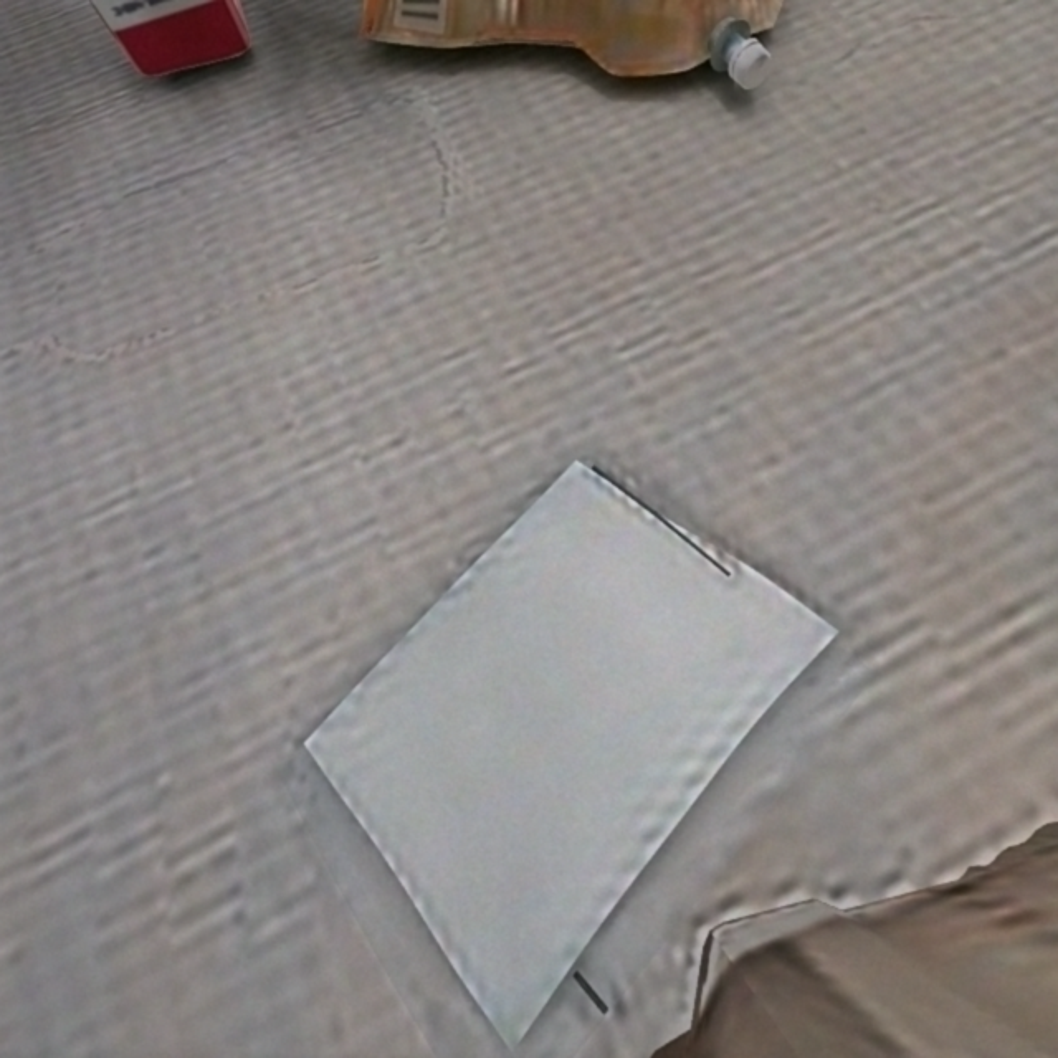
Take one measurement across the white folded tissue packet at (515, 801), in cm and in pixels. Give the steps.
Real size ≈ 14.7 cm
Edge pixels: (383, 968), (717, 548)
Size in pixels = sqrt((717 - 383)^2 + (968 - 548)^2) = 537 px
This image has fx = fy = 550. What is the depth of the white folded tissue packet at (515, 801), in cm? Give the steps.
Depth = focal length * real size / size in pixels = 550 * 14.7 / 537 = 15.1 cm
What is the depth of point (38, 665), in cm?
18.0
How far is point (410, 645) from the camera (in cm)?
16.8
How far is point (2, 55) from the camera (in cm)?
29.3
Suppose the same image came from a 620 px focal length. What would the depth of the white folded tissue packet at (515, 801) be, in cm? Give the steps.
Depth = focal length * real size / size in pixels = 620 * 14.7 / 537 = 17.0 cm
